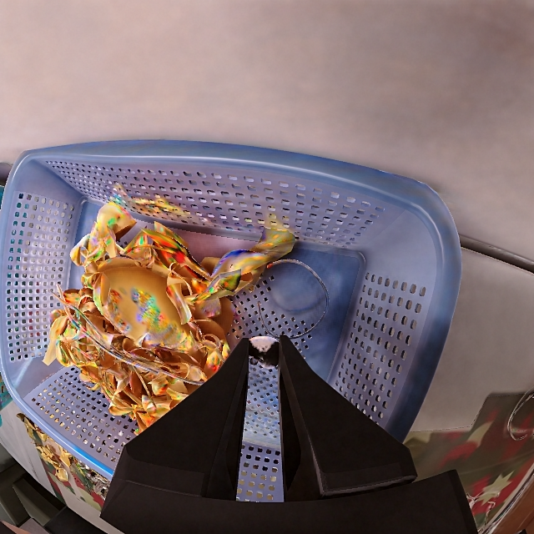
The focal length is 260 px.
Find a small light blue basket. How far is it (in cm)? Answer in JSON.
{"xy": [424, 230], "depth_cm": 9.1}
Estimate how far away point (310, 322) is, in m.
0.151
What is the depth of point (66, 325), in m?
0.137
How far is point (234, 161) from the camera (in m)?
0.095
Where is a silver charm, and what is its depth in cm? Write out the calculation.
Location: (264, 352)
Edge pixels: (248, 352), (278, 352)
Apparent size = 278 - 248 = 30 px
Physical size ≈ 1.3 cm
Distance = focal length · physical size / apparent size = 260 · 1.3 / 30 = 11.3 cm
